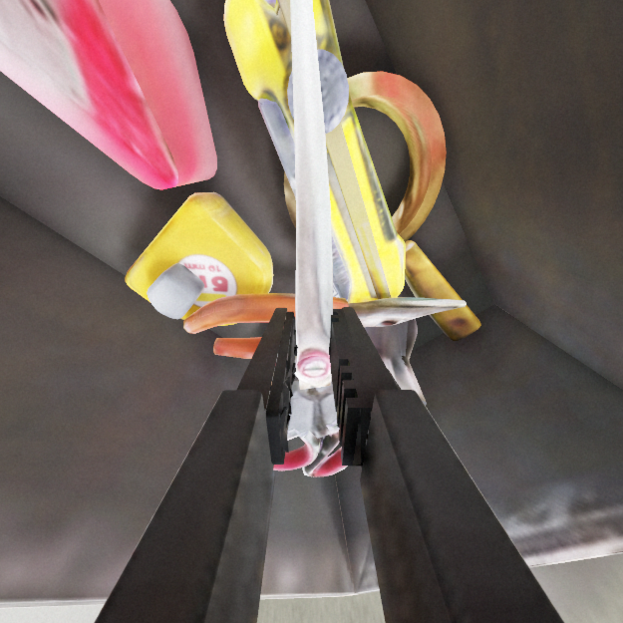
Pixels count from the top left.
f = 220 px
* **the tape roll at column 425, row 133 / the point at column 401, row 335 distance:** 12.7 centimeters.
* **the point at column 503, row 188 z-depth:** 10.0 centimeters.
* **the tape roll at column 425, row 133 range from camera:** 10.4 centimeters.
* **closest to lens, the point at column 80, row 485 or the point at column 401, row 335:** The point at column 80, row 485.
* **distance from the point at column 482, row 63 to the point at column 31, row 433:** 20.8 centimeters.
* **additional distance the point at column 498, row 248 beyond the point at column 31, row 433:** 5.2 centimeters.
